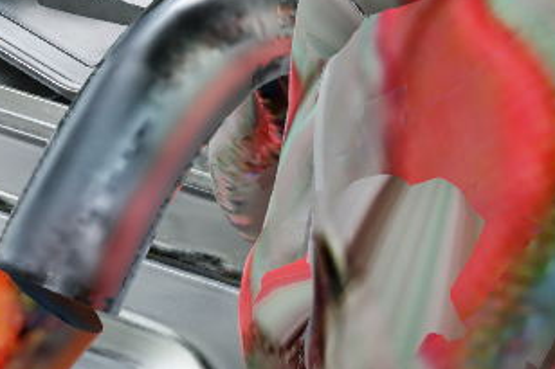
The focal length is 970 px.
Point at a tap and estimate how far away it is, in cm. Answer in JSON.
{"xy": [182, 76], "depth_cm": 14.4}
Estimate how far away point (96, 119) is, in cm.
14.3
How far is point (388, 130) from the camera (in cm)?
11.5
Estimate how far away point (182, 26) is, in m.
0.144
